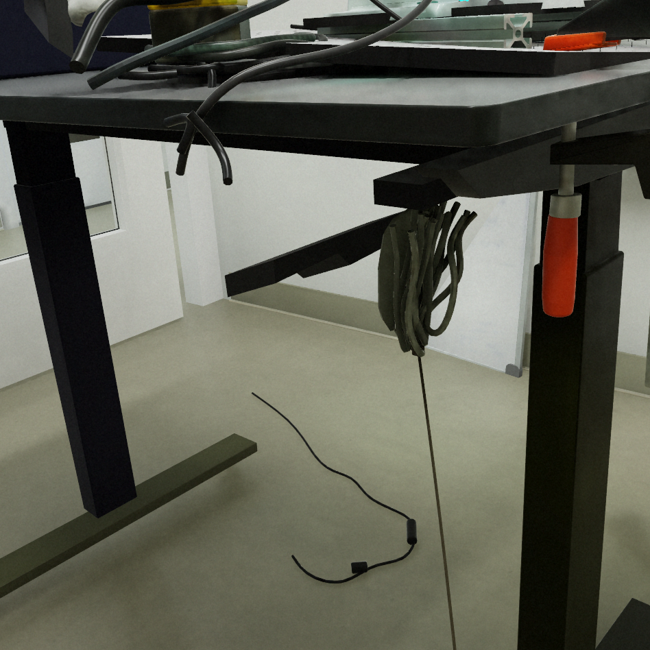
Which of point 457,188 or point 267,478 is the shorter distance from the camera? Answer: Closer: point 457,188
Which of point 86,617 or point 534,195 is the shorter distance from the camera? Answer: Closer: point 86,617
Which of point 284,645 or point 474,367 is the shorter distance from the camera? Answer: Closer: point 284,645
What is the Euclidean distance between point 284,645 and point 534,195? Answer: About 114 cm.
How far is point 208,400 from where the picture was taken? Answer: Roughly 192 cm from the viewpoint.
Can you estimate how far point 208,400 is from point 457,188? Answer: I get 152 cm.
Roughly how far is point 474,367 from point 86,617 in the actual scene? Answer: The distance is about 113 cm.
